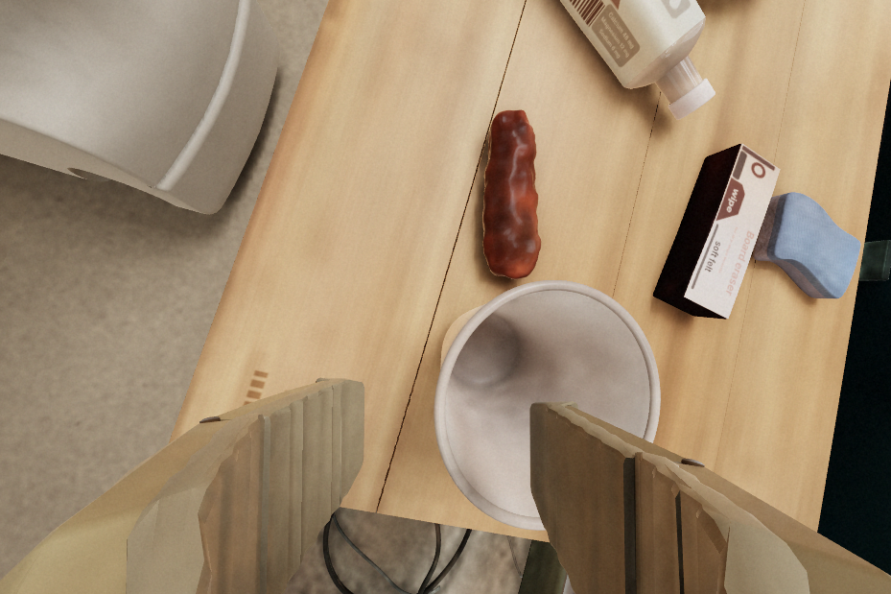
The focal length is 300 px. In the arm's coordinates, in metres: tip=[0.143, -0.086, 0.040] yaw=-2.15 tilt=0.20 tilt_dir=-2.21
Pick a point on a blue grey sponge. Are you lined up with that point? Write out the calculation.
Blue grey sponge: at (787, 233)
Going straight down, the gripper lands at: (444, 413)
Gap right in the picture ~ 0.356 m
Gap up in the picture ~ 0.101 m
Picture right, in the arm's axes = (cos(yaw), sin(yaw)) = (cos(-2.15), sin(-2.15)) = (-0.547, -0.837)
Picture up, in the arm's axes = (-sin(yaw), cos(yaw)) = (0.837, -0.547)
Move = gap right * picture right + gap up * picture up = 0.356 * (-0.547, -0.837) + 0.101 * (0.837, -0.547) = (-0.110, -0.353) m
Goal = tip + move = (0.143, -0.086) + (-0.110, -0.353) = (0.033, -0.439) m
Length of the move = sqrt((-0.110)**2 + (-0.353)**2) = 0.370 m
Lined up (within 0.02 m)? 0.370 >= 0.02, so no
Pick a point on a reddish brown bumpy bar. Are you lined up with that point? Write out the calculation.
Reddish brown bumpy bar: at (504, 175)
Going straight down, the gripper lands at: (444, 413)
Gap right in the picture ~ 0.060 m
Gap up in the picture ~ 0.133 m
Picture right, in the arm's axes = (cos(yaw), sin(yaw)) = (cos(-2.15), sin(-2.15)) = (-0.547, -0.837)
Picture up, in the arm's axes = (-sin(yaw), cos(yaw)) = (0.837, -0.547)
Move = gap right * picture right + gap up * picture up = 0.060 * (-0.547, -0.837) + 0.133 * (0.837, -0.547) = (0.079, -0.123) m
Goal = tip + move = (0.143, -0.086) + (0.079, -0.123) = (0.222, -0.209) m
Length of the move = sqrt(0.079**2 + (-0.123)**2) = 0.146 m
Lined up (within 0.02 m)? 0.146 >= 0.02, so no
